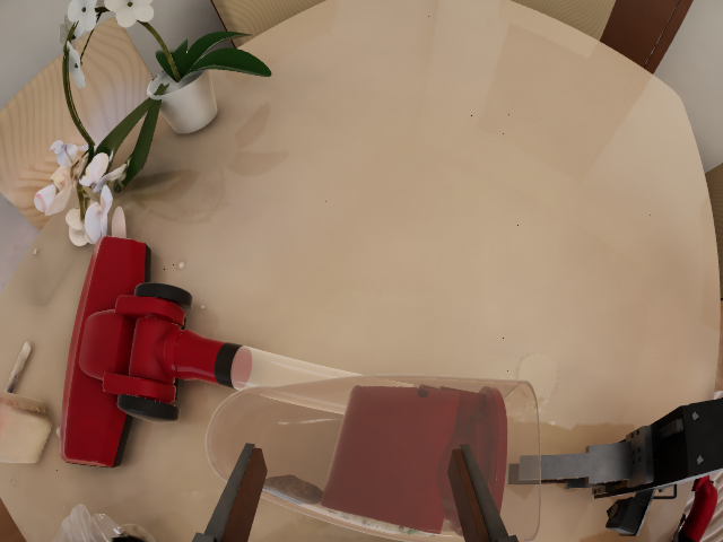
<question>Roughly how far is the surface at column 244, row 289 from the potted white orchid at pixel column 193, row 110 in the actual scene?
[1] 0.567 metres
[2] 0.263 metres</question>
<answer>2</answer>
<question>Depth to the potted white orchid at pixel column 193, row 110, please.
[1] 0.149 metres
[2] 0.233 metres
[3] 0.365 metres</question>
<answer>3</answer>
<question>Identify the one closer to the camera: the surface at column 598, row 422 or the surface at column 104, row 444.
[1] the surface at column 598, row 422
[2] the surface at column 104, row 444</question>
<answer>2</answer>
